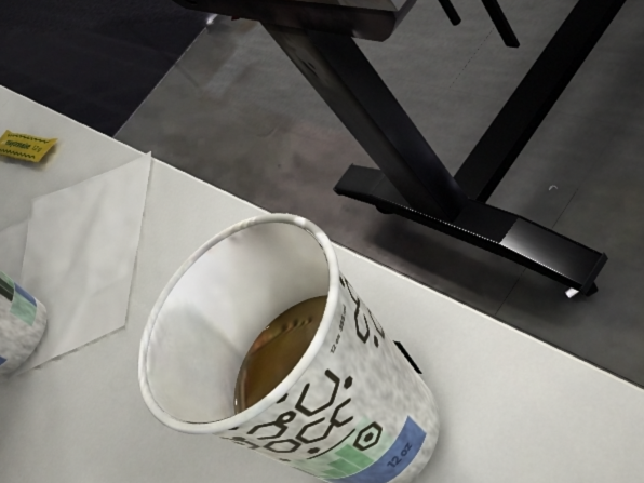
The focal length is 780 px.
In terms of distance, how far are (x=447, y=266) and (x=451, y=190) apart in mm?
239

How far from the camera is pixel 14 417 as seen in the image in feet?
1.724

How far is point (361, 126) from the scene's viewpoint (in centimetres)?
122.0

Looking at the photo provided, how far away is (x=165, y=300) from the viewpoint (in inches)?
12.35

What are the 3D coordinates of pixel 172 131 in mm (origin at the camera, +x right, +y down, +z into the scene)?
(-462, -341, 2411)

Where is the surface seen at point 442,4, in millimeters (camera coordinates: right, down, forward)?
(143, -282, 915)

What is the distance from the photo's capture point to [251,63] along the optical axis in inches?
93.79

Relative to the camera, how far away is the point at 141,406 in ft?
1.518

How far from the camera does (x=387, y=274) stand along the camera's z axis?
41.3 cm

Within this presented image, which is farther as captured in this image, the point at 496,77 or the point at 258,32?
the point at 258,32

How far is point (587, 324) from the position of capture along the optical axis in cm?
128.1

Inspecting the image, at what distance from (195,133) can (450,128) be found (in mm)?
898

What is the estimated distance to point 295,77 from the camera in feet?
7.221

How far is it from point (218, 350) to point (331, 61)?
806mm

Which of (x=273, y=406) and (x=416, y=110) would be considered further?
(x=416, y=110)

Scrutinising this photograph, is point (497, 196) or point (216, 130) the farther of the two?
point (216, 130)

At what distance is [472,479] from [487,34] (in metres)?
1.668

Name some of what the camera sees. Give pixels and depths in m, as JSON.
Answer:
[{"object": "patterned paper cup", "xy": [241, 340], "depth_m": 0.340}, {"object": "yellow packet", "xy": [22, 149], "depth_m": 0.744}, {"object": "white paper napkin", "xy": [71, 241], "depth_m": 0.607}]
